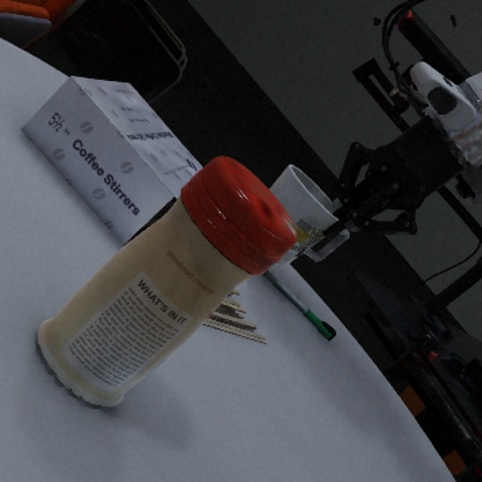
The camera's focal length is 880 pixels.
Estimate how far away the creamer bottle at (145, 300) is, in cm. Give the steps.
Real size ≈ 13.5 cm
Endpoints: (60, 380), (210, 241)
Apparent size = sqrt((210 - 60)^2 + (380 - 241)^2) = 205 px
Distance from the camera = focal length * real size / apparent size = 880 * 13.5 / 205 = 58.0 cm
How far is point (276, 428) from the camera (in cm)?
79.5
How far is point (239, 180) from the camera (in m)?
0.534
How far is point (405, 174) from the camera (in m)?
1.004
